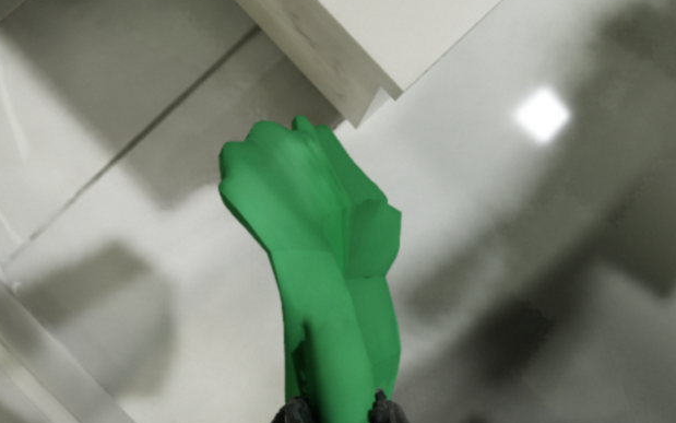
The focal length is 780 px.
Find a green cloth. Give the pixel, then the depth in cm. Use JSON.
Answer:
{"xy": [331, 275], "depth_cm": 10.7}

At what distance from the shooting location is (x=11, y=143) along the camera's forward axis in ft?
2.171

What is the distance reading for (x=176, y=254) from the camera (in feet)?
2.190

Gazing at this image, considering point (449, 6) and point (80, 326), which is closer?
point (449, 6)

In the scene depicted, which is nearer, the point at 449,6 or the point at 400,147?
the point at 449,6

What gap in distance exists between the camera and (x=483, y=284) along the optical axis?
676 millimetres

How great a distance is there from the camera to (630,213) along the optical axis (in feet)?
2.226

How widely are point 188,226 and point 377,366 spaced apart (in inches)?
15.66

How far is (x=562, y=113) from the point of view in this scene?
0.675m

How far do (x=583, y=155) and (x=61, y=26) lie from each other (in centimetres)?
46.1

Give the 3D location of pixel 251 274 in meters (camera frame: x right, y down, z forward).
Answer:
(-0.072, 0.053, 0.670)

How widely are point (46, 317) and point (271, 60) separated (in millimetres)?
284

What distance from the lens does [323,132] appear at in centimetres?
25.1

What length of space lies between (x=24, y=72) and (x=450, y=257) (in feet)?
1.287

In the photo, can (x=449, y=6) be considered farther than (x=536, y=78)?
No

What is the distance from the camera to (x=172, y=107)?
665 mm

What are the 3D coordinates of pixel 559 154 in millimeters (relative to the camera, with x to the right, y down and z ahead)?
(193, -50, 676)

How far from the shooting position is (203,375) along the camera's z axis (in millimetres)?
670
